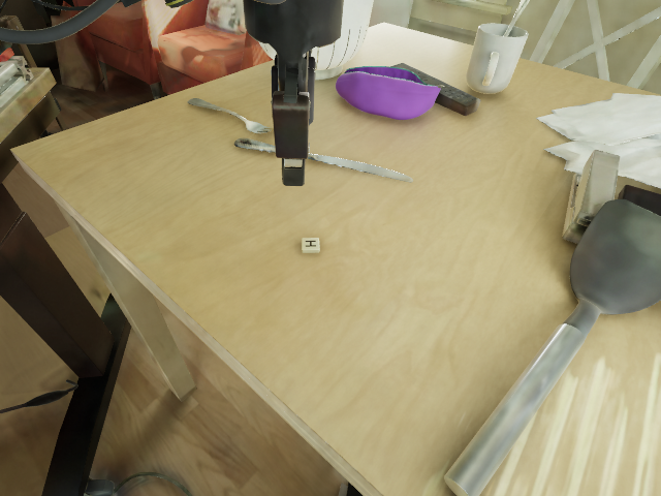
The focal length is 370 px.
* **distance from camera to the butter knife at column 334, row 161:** 20.0 inches.
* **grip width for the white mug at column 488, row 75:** 3.1 inches.
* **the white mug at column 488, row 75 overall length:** 4.9 inches.
